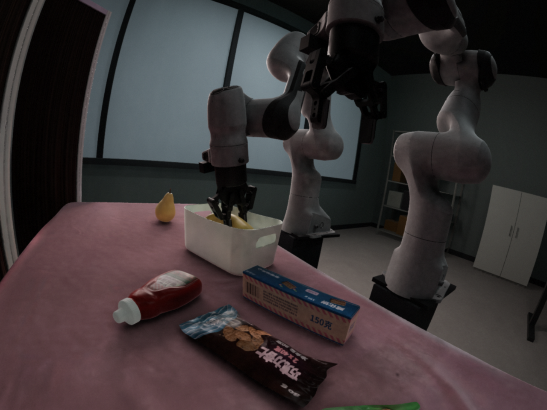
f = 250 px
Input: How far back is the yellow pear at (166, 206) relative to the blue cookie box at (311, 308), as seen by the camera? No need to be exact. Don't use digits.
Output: Forty-four centimetres
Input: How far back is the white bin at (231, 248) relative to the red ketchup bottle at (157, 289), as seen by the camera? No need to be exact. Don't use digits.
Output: Sixteen centimetres
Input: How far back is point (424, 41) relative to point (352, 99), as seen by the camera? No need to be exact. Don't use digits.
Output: Eleven centimetres
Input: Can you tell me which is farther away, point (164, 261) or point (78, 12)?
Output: Point (78, 12)
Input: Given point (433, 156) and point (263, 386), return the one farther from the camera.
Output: Point (433, 156)
